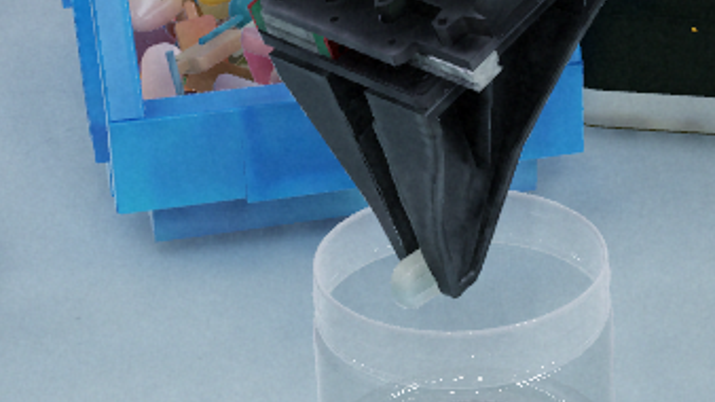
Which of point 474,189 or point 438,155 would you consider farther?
point 474,189

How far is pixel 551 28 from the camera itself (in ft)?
2.14

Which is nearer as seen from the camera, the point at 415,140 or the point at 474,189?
the point at 415,140

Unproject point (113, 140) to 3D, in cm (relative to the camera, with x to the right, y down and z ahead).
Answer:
(-7.5, -1.9, 77.8)

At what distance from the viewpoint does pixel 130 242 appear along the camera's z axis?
826mm

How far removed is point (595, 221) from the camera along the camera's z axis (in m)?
0.82

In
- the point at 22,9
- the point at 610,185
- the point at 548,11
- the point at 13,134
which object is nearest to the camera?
the point at 548,11

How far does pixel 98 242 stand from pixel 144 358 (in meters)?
0.08

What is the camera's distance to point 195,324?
0.78 meters

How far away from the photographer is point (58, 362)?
76.2cm

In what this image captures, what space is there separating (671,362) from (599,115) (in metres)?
0.16

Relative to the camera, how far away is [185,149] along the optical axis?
2.572 feet

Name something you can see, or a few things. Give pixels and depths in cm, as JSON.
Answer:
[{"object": "ice lolly", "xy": [422, 284], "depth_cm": 66.5}]

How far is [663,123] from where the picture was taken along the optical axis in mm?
871

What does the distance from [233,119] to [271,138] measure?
14 millimetres

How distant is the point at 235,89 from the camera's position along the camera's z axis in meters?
0.79

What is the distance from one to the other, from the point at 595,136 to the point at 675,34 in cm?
4.7

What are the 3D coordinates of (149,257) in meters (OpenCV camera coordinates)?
(-0.068, 0.018, 0.817)
